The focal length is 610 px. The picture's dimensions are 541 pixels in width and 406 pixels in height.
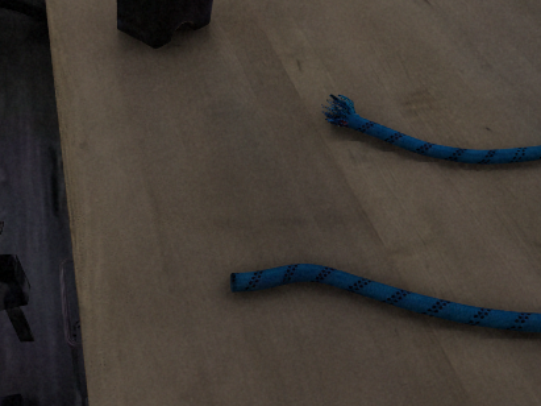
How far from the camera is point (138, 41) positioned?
0.663m

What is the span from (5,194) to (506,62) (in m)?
1.378

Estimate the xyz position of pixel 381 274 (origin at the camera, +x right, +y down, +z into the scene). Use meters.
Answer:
(0.081, 0.053, 0.467)

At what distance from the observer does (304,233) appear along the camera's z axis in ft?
1.603

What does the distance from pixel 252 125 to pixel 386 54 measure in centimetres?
19.1

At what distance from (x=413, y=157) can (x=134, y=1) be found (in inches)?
12.62

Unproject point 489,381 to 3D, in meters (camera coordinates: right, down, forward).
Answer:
(0.140, 0.115, 0.414)

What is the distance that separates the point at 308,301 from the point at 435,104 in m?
0.273

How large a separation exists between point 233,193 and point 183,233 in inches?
2.40

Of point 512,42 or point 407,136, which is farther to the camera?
point 512,42

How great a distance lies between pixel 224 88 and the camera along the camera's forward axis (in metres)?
0.613

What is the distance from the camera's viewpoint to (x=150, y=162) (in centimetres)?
53.1

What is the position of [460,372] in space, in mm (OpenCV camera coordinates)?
(122, 111, 417)

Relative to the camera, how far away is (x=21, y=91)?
77.12 inches

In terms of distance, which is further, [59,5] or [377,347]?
[59,5]

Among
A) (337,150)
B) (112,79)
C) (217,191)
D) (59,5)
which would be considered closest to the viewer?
(217,191)

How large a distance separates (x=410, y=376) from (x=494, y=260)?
0.129 m

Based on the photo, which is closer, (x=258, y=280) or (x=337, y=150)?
(x=258, y=280)

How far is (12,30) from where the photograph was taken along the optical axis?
2.206 m

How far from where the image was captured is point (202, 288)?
0.444 m

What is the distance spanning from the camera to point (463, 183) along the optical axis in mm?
543

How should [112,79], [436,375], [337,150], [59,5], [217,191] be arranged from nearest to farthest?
[436,375] → [217,191] → [337,150] → [112,79] → [59,5]

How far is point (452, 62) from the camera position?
0.672m
